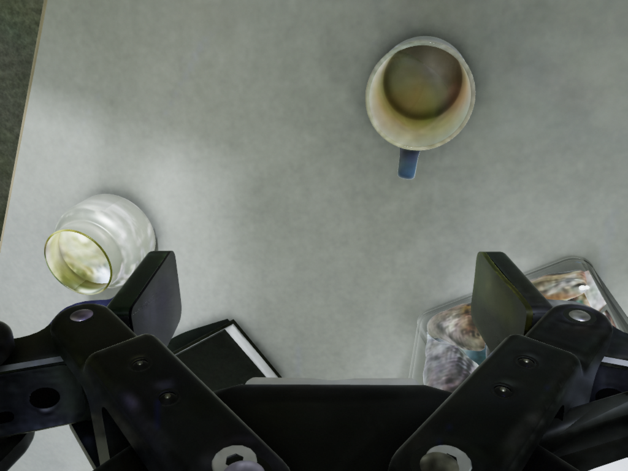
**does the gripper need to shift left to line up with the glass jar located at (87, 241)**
Yes

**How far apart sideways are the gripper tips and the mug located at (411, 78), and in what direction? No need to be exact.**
Right: 6 cm

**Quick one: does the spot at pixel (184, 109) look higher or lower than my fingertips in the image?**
Higher

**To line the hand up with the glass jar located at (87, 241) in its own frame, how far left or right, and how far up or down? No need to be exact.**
Left: 19 cm, then down: 9 cm

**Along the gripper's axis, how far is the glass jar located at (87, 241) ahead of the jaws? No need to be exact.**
~24 cm

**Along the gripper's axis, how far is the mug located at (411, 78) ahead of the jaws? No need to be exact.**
~21 cm

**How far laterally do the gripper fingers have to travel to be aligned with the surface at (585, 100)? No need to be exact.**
Right: 17 cm

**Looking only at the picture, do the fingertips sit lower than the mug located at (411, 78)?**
Yes

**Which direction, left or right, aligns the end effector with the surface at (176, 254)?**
Left

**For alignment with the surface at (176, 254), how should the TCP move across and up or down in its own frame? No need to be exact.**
Left: 13 cm, then down: 11 cm

